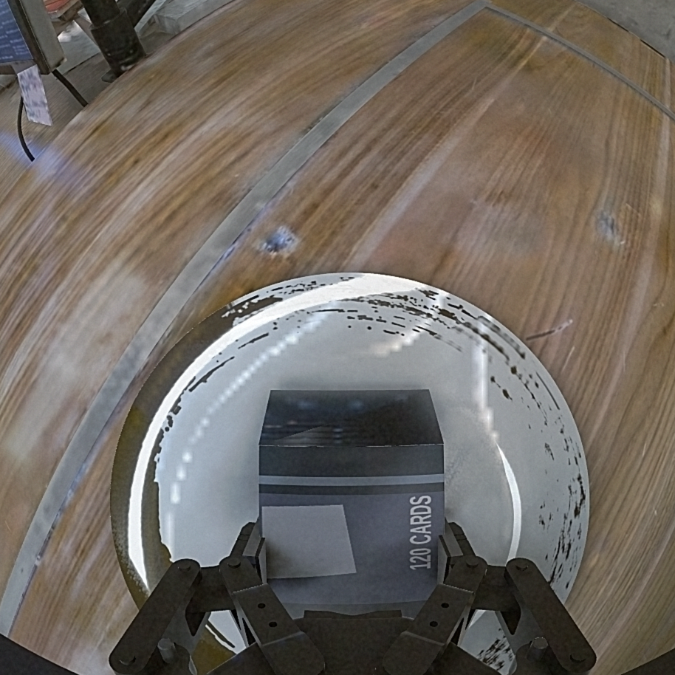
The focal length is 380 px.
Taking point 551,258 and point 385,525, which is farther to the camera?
point 551,258

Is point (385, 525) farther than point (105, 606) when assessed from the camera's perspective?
No

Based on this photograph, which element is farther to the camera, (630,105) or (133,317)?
(630,105)

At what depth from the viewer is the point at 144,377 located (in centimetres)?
20.3

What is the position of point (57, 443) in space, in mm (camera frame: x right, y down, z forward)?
(-183, 68, 193)

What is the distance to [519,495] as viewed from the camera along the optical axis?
0.574 ft

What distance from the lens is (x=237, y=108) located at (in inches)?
10.18

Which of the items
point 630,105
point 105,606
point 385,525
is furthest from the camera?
point 630,105

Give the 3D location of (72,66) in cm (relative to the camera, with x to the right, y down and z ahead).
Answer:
(-40.3, -40.8, 36.7)

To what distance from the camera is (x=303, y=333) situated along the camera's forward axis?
20.0 cm

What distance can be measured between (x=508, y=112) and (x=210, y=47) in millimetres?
294

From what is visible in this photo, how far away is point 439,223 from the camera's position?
223 mm

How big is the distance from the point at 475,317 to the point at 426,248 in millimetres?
55

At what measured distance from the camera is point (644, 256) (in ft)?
0.707

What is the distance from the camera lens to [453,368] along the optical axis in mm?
194

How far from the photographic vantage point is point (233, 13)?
0.312 meters

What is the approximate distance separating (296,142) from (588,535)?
32.3cm

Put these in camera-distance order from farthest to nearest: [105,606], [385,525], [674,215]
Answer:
1. [674,215]
2. [105,606]
3. [385,525]

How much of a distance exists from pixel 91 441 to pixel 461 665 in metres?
0.222

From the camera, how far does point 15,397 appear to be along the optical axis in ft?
0.661

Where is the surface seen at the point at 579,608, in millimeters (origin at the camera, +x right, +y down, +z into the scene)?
(147, 166, 155)

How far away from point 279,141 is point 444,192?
122 millimetres

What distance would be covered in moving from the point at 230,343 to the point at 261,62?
0.266 metres
